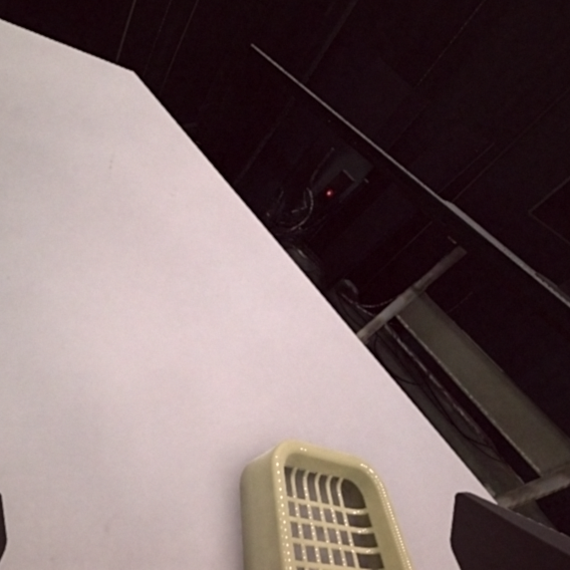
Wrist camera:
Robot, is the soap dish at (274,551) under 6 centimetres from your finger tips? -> No.
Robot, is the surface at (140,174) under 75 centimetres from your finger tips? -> Yes.
